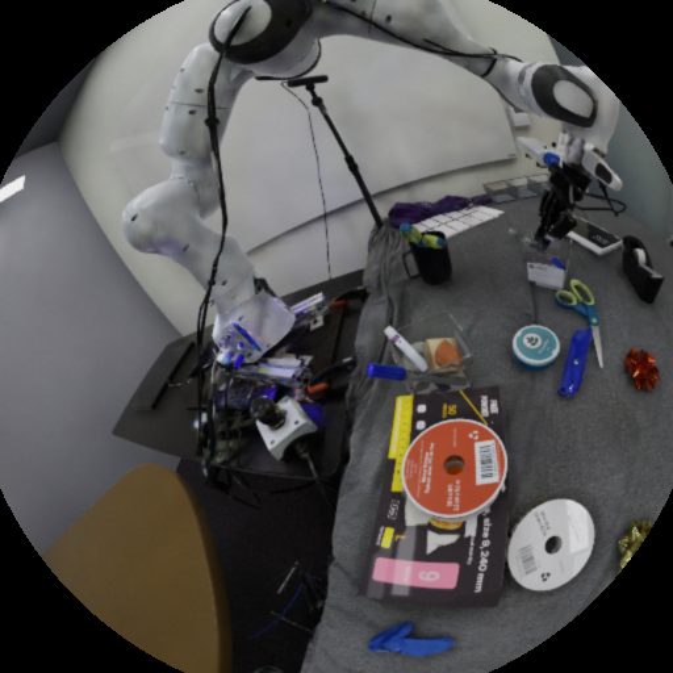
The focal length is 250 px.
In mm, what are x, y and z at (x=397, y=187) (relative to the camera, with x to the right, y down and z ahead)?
(252, -616, 906)

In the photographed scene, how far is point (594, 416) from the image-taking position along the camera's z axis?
192mm

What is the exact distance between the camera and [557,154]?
18.5 centimetres

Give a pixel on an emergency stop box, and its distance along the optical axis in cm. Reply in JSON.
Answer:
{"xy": [279, 427], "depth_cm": 35.7}

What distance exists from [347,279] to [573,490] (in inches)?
28.27

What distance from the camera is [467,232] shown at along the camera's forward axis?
2.137 feet

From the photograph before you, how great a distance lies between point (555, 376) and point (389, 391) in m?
0.258

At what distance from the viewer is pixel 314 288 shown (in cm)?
79.9

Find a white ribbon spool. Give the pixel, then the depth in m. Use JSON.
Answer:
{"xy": [557, 519], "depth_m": 0.135}

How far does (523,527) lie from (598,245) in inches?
24.06

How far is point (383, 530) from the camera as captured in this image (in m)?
0.195

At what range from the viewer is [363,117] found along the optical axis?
0.708 metres

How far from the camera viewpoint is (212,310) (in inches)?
62.69

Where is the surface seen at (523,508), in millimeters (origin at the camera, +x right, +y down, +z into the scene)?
(205, 188, 179)

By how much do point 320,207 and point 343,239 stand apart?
0.193 metres

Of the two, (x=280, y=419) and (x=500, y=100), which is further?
(x=500, y=100)

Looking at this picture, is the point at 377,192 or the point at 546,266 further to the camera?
the point at 377,192

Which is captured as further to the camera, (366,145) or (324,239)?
(324,239)

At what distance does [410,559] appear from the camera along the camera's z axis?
161mm
